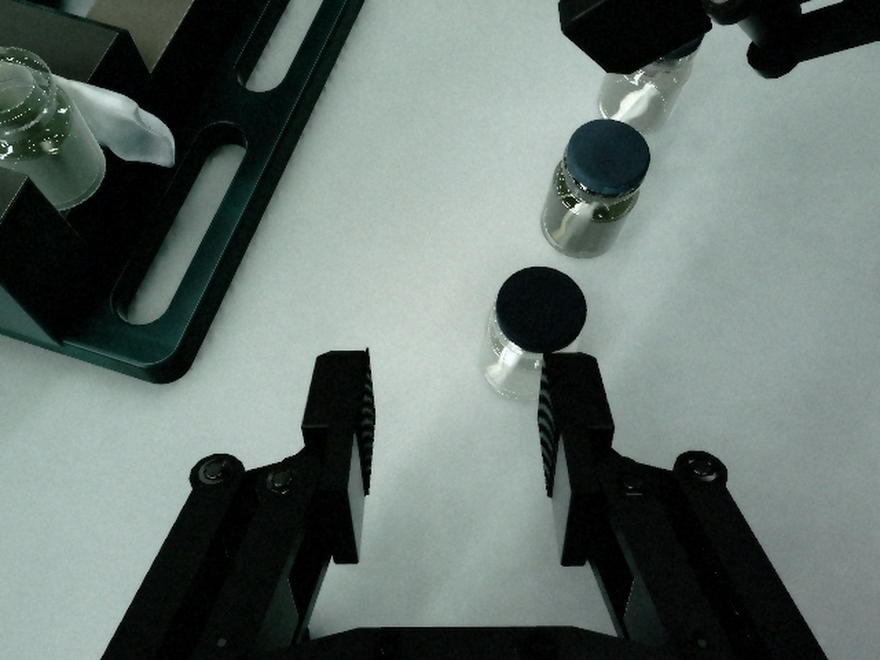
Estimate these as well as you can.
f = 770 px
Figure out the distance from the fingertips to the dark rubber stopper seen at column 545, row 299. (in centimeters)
~3.5cm
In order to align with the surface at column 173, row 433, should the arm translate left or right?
left
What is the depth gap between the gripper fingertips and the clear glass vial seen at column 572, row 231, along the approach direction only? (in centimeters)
~6.3cm
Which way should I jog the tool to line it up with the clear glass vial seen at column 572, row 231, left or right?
right
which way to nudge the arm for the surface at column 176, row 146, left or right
left
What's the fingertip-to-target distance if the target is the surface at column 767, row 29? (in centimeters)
~7.2cm
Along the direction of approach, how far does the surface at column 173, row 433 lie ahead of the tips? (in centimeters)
~2.3cm
